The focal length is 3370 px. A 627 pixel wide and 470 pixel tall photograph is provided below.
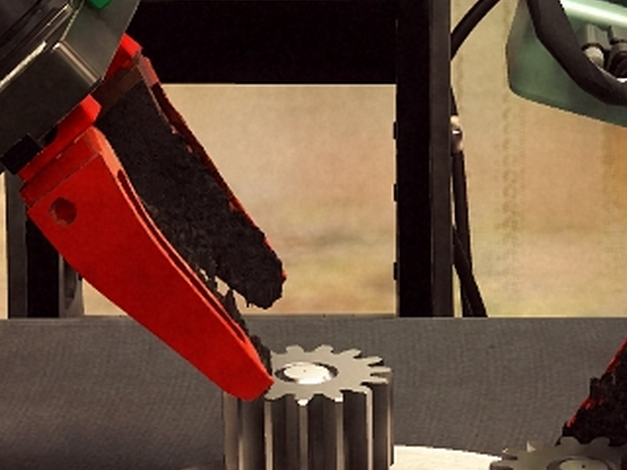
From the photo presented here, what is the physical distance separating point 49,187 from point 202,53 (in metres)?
0.521

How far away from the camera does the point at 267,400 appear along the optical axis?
2.662ft

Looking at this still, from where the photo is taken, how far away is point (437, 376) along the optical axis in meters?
0.924

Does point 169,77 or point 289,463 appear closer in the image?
point 289,463

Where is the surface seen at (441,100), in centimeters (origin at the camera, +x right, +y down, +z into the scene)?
(4.7, -4.9, 124.2)

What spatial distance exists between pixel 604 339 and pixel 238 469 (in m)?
0.161

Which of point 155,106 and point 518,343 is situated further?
point 518,343

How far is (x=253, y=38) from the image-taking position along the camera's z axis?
1.244 metres

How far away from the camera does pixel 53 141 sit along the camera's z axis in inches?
28.63

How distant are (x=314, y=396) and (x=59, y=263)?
17.87 inches

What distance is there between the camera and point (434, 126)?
4.081 ft

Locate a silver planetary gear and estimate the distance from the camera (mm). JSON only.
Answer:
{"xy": [292, 418], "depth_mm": 817}

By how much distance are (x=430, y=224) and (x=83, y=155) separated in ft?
1.746

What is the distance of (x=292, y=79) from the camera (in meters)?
1.248

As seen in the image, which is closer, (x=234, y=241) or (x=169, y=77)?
(x=234, y=241)

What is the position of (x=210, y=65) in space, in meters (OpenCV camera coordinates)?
(-0.038, -0.063, 1.248)

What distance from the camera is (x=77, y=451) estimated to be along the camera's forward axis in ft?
2.867

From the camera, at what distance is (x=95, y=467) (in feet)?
2.830
